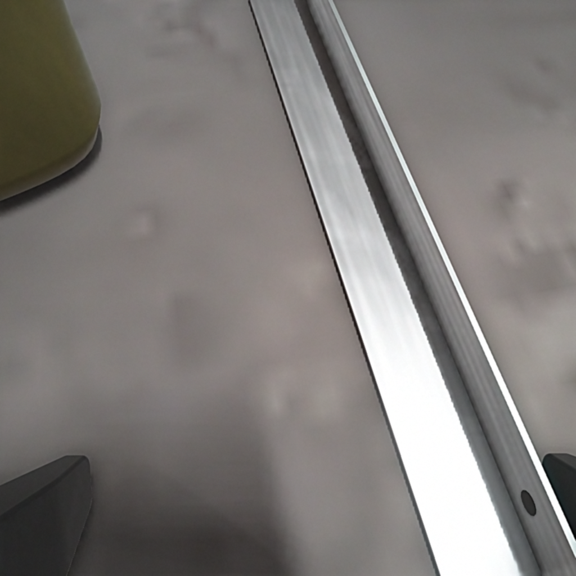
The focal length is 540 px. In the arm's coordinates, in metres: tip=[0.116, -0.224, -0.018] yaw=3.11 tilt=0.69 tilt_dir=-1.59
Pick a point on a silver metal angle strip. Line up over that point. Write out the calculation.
Silver metal angle strip: at (426, 377)
Where the gripper would land: (315, 485)
Offset right in the image ≈ 0.025 m
Offset up in the image ≈ 0.023 m
Image right, in the arm's axes = (cos(yaw), sin(yaw)) = (cos(3.11), sin(3.11)) = (-1.000, 0.032)
Image up, in the arm's axes = (-sin(yaw), cos(yaw)) = (-0.032, -1.000)
Move = offset right * image right + offset up * image up = 0.025 * (-1.000, 0.032) + 0.023 * (-0.032, -1.000) = (-0.026, -0.022) m
New position = tip + move = (0.116, -0.224) + (-0.026, -0.022) = (0.090, -0.246) m
Length of the move = sqrt((-0.026)^2 + (-0.022)^2) = 0.034 m
Lined up already (within 0.02 m)? 0.034 >= 0.02, so no
